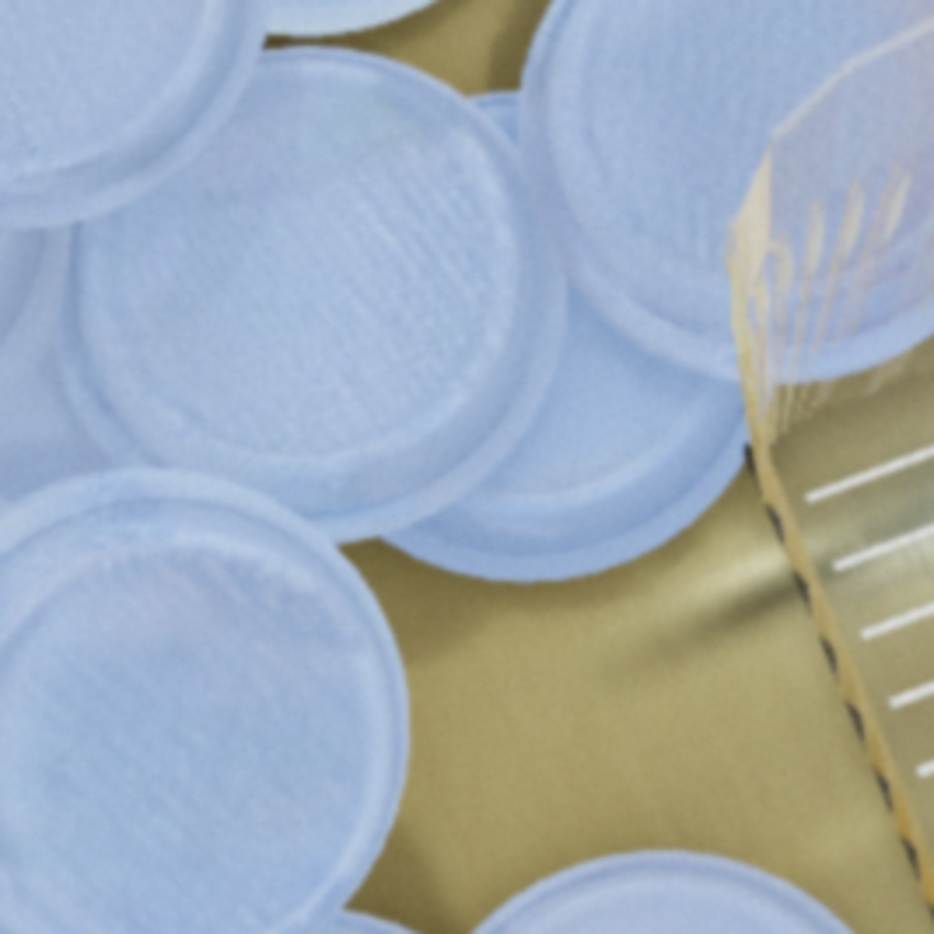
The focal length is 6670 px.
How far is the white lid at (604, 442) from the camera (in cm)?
112.4
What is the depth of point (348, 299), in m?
1.080
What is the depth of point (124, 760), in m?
1.033
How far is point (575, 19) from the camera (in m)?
1.085
